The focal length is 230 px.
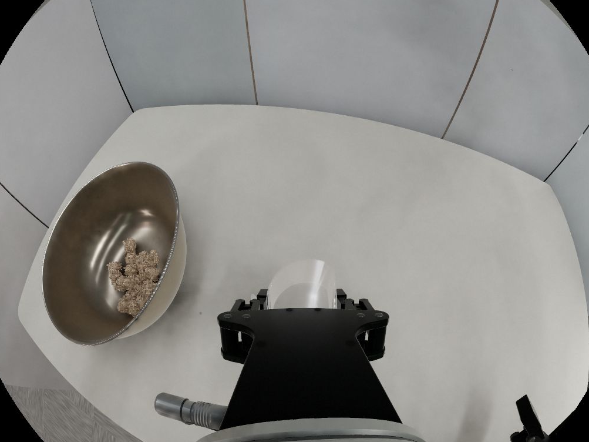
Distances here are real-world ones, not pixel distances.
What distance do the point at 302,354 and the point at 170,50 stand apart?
1.873 ft

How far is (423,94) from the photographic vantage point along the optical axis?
0.34 metres

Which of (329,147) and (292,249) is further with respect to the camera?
(329,147)

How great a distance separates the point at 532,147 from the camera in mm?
318

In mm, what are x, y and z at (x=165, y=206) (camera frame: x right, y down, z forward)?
(-170, -19, 272)

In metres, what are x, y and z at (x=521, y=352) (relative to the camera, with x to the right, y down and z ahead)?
(0.328, 0.191, 0.177)

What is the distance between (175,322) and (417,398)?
289 mm

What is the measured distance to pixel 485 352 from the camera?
0.19m

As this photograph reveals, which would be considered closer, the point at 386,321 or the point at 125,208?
the point at 386,321

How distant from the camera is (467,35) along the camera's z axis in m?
0.21

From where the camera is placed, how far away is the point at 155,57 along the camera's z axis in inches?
14.55

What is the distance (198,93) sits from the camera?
0.45m

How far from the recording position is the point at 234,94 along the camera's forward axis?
43.9cm

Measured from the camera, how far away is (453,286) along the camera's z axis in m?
0.24

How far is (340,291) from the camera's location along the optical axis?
0.17 metres

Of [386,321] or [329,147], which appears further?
[329,147]

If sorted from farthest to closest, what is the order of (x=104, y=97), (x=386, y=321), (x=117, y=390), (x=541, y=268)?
(x=104, y=97) > (x=541, y=268) > (x=117, y=390) > (x=386, y=321)

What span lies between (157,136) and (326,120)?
1.155ft

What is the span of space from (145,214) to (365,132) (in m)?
0.39

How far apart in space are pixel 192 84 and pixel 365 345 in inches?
22.30

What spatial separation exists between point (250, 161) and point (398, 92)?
0.975ft

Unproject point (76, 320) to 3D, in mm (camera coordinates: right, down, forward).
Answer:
(-252, 114, 163)

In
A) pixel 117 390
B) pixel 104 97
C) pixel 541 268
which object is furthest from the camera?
pixel 104 97
